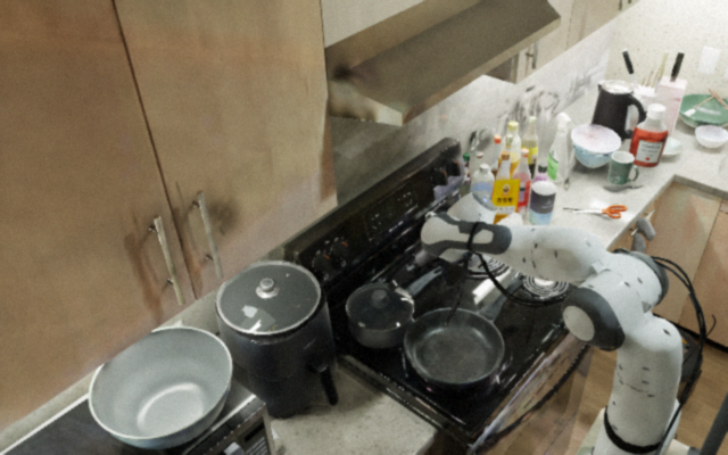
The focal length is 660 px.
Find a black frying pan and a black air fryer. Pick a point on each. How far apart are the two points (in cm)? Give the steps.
Black frying pan: at (428, 352), depth ~ 185.0 cm
Black air fryer: at (288, 352), depth ~ 164.3 cm
Difference across the image ~ 36.8 cm
Depth difference = 185.0 - 164.3 = 20.7 cm
Distance = sqrt(difference across the image**2 + depth difference**2) = sqrt(36.8**2 + 20.7**2) = 42.2 cm
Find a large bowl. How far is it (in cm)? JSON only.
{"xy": [129, 397], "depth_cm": 146.4}
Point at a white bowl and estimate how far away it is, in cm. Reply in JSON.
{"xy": [703, 132], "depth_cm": 279.2}
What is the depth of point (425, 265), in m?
1.646
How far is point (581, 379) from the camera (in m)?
2.291
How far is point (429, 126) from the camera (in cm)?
224.2
